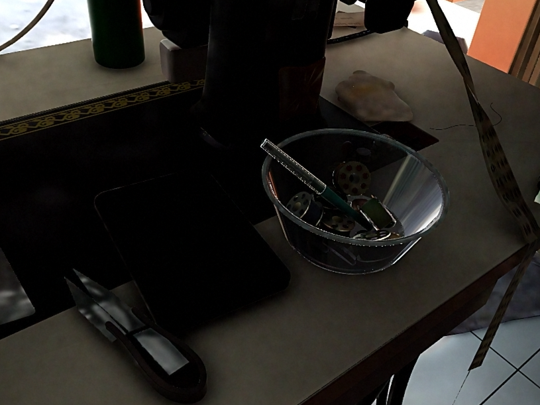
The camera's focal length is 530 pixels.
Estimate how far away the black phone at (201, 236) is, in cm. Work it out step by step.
True span ≈ 7.1 cm
Endpoints: (129, 274), (243, 214)
Span in the image = √((243 - 129)² + (274 - 214)²) = 129 px
Depth = focal length · true span / span in the image = 530 · 7.1 / 129 = 29.2 cm
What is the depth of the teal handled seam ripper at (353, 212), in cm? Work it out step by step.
True span ≈ 3.6 cm
Endpoints: (323, 190), (372, 227)
Span in the image = √((372 - 323)² + (227 - 190)²) = 61 px
Depth = focal length · true span / span in the image = 530 · 3.6 / 61 = 31.3 cm
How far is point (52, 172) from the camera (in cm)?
32.3
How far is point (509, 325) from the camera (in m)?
1.234
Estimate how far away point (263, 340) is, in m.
0.243
